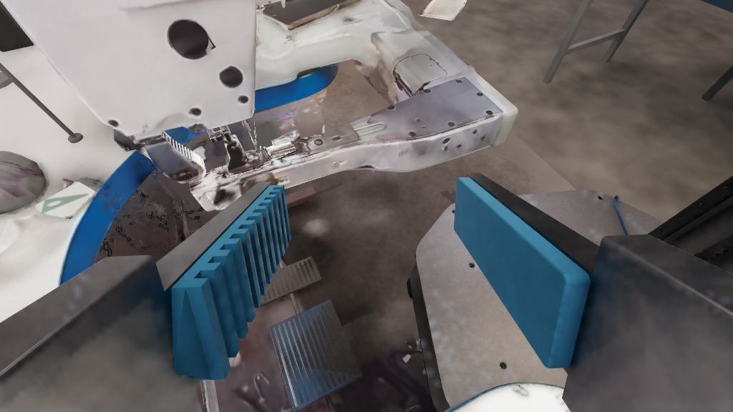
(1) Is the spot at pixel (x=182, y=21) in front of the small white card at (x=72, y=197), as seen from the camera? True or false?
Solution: true
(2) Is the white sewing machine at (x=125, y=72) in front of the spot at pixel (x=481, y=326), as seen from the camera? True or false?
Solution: true
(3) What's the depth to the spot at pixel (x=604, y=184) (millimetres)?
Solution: 1292 mm
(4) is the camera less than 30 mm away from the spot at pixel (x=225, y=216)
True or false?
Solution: false
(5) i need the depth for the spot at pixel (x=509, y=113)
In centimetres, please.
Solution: 38.1 cm
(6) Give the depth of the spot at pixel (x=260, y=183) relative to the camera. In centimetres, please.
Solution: 8.4 cm
